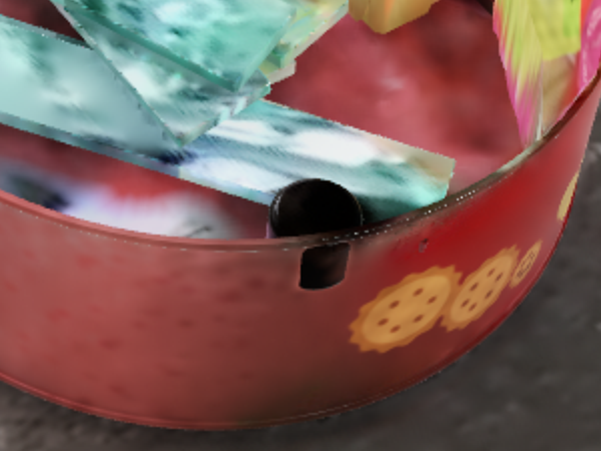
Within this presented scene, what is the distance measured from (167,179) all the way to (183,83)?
0.085ft

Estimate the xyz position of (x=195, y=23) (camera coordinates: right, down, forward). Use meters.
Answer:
(-0.028, -0.054, 0.504)

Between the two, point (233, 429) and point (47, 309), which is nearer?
point (47, 309)

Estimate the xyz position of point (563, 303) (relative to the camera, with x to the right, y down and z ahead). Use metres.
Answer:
(0.080, 0.024, 0.567)

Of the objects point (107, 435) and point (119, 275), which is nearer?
point (119, 275)

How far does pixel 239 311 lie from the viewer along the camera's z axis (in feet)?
1.593

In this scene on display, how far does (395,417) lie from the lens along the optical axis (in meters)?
0.538

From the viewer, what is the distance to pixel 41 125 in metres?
0.497

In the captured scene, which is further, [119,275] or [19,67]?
[19,67]

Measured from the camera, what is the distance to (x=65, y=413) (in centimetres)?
53.1

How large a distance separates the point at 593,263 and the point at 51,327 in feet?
0.571

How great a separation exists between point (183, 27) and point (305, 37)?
35 mm

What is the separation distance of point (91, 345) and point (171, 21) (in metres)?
0.089

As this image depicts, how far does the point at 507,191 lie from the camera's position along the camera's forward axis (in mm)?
493

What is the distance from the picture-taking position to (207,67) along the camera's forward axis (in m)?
0.496

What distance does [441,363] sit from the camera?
54.5cm

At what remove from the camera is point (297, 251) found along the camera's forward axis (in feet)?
1.535

